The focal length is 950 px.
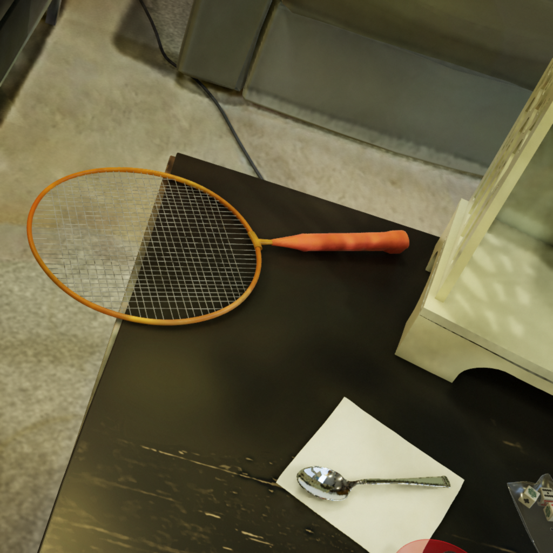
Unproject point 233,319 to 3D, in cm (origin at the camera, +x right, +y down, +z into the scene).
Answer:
(-5.3, 5.3, 115.8)

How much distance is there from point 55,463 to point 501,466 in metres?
0.668

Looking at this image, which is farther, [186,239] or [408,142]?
[408,142]

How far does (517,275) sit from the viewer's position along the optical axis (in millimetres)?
1255

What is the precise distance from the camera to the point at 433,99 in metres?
2.198

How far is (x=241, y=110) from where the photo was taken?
7.381 feet

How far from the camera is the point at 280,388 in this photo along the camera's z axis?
110.0 centimetres

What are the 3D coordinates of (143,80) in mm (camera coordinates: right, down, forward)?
(-312, -460, 2216)

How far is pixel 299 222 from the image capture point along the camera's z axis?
1.342m

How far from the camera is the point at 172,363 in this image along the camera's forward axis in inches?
42.34

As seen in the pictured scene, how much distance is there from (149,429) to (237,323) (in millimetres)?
207

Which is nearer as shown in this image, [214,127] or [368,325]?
[368,325]

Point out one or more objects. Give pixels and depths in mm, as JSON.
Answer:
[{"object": "orange badminton racket", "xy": [386, 243], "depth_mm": 1319}, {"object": "silver spoon", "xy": [337, 487], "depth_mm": 1014}]

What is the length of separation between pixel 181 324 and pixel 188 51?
118.9 centimetres

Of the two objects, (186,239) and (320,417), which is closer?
(320,417)

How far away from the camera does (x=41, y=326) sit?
159.6 centimetres

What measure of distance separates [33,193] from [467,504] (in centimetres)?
111.0

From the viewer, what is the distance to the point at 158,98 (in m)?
2.181
